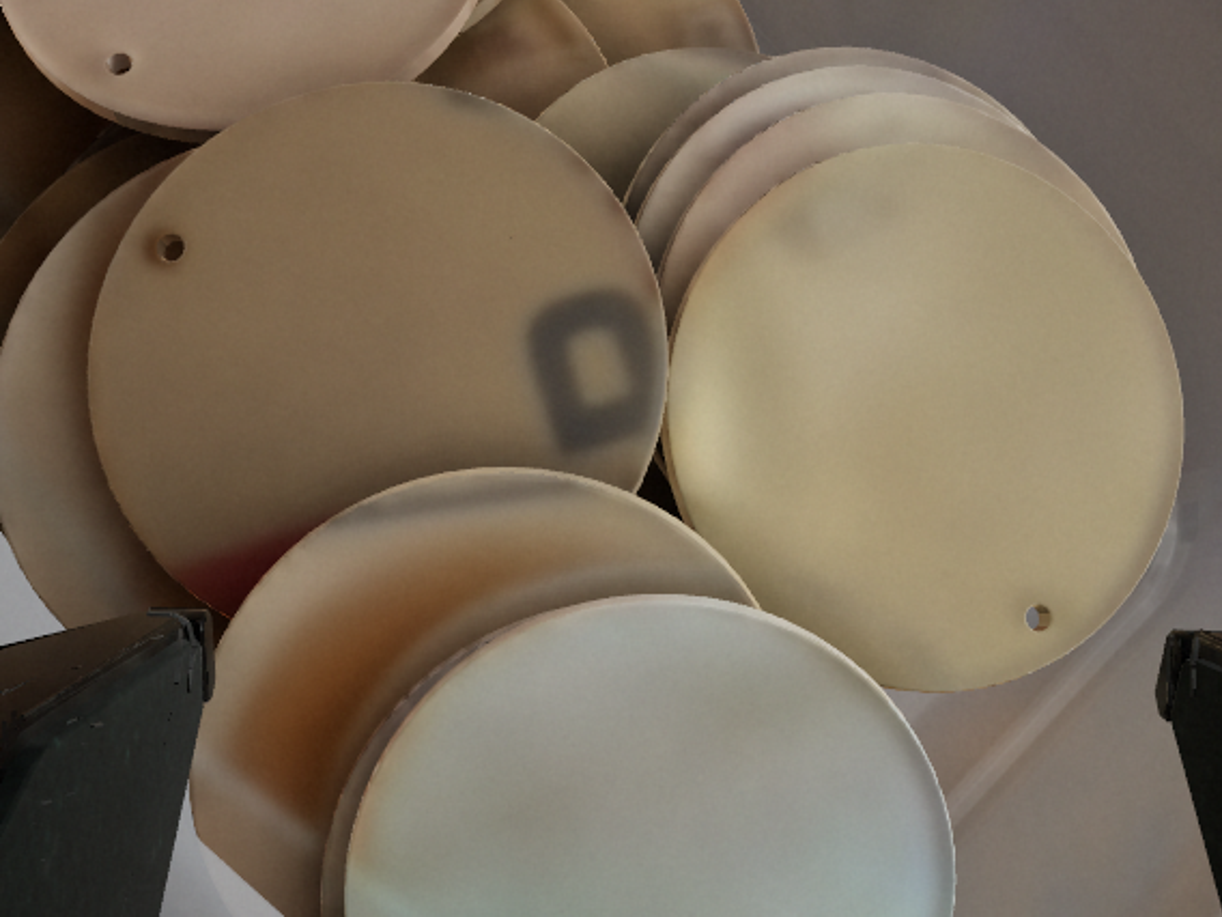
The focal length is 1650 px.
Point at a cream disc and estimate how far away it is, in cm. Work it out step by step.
Position in the image: (874, 487)
Endpoints: (701, 263), (1152, 556)
Apparent size = √((1152 - 701)² + (556 - 263)²) = 538 px
Actual size ≈ 4.8 cm
Depth = focal length × actual size / apparent size = 1650 × 4.8 / 538 = 14.7 cm
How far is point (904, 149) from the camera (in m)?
0.15
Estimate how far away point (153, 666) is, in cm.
8.6
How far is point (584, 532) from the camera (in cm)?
12.9
